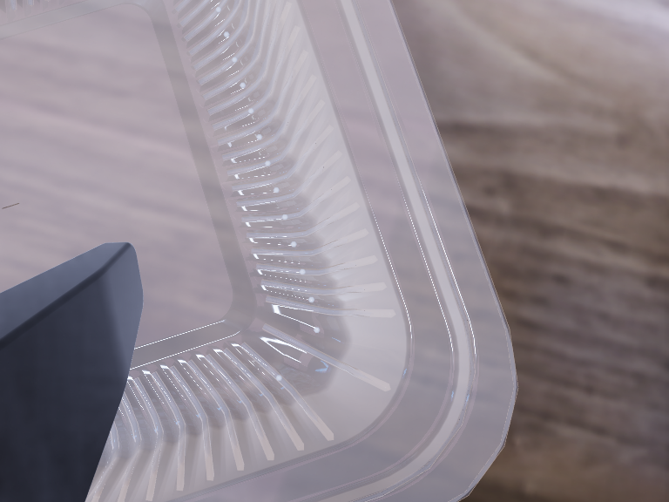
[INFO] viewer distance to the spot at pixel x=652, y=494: 13.1 centimeters
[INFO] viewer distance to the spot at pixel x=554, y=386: 13.3 centimeters
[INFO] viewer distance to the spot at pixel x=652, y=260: 13.7 centimeters
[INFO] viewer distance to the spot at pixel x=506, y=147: 13.9 centimeters
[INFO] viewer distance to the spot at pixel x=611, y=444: 13.2 centimeters
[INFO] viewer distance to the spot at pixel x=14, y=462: 7.6 centimeters
